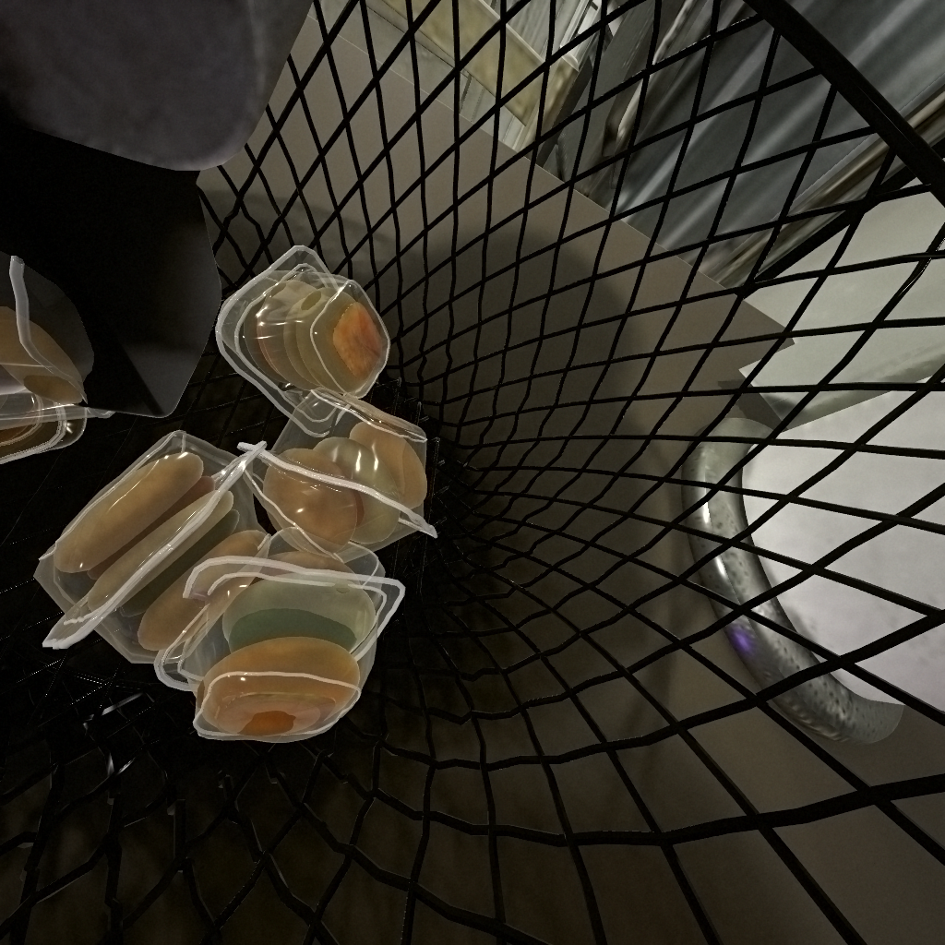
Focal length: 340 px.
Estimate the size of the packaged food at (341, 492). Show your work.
True size ≈ 3.5 cm
Edge pixels: (331, 390), (348, 551)
Size in the image = √((348 - 331)² + (551 - 390)²) = 162 px
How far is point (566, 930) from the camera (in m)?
0.088
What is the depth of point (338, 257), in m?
0.135
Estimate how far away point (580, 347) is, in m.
0.187
